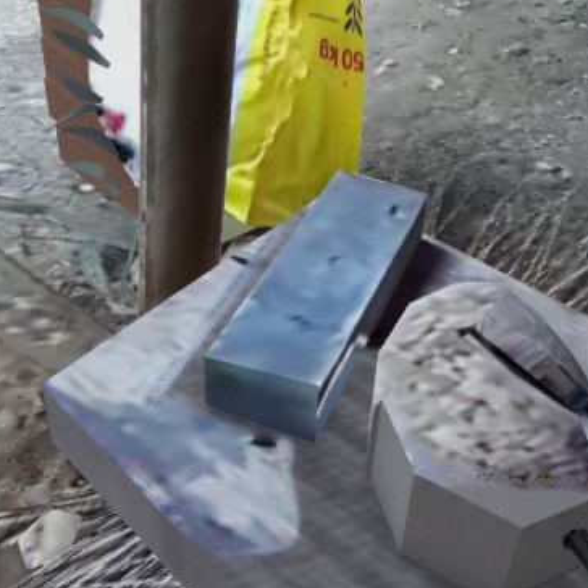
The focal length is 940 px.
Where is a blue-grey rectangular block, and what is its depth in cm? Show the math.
Position in the image: (312, 315)
Edges: (265, 272), (374, 328)
Size in pixels = sqrt((374 - 265)^2 + (328 - 272)^2) = 123 px
Actual size ≈ 4.8 cm
Depth = focal length * actual size / size in pixels = 940 * 4.8 / 123 = 36.7 cm
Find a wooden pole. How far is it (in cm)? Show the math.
Position in the image: (176, 184)
Edges: (140, 67), (233, 70)
Size in pixels = sqrt((233 - 140)^2 + (70 - 67)^2) = 93 px
Actual size ≈ 6.7 cm
Depth = focal length * actual size / size in pixels = 940 * 6.7 / 93 = 67.7 cm
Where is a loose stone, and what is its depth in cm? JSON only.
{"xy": [39, 535], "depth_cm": 80.1}
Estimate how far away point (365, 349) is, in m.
0.38
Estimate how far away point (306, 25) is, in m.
1.02
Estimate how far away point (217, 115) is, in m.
0.72
